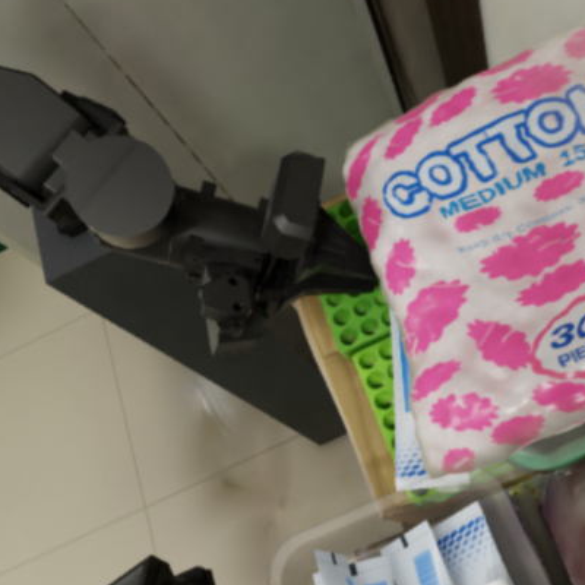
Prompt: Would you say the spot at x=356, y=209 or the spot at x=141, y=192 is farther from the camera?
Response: the spot at x=356, y=209

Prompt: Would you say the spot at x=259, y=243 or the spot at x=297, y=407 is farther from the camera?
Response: the spot at x=297, y=407

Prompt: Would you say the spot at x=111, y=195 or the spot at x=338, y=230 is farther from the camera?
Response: the spot at x=338, y=230

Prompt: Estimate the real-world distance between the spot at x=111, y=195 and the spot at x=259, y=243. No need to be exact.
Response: 12 centimetres

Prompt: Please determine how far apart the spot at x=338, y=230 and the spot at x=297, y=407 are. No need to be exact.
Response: 83 centimetres

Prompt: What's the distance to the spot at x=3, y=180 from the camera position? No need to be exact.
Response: 46 centimetres

